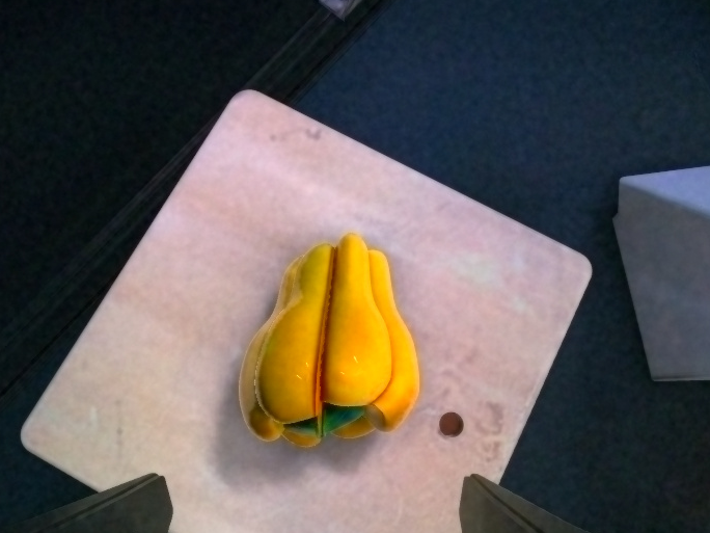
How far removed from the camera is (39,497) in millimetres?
290

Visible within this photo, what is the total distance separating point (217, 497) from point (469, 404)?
89 millimetres

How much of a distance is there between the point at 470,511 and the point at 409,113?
0.27m

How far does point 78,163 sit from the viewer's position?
0.837 feet

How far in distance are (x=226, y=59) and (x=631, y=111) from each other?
9.27 inches

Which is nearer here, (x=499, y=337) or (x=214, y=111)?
(x=499, y=337)

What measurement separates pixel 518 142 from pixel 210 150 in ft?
0.64

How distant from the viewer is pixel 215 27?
269mm

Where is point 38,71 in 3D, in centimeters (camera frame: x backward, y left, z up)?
(-20.4, 11.3, 7.0)

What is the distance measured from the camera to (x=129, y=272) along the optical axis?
0.20 m

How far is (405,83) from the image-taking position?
1.119 feet

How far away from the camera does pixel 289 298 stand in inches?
6.85

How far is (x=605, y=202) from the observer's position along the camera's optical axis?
0.33 m

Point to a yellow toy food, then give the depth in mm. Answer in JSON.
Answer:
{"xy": [357, 336], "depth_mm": 150}

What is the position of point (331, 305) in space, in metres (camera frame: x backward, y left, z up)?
(-0.161, 0.007, -0.011)

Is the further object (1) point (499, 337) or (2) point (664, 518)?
(2) point (664, 518)

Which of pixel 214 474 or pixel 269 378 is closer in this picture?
pixel 269 378

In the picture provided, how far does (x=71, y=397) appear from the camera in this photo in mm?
194
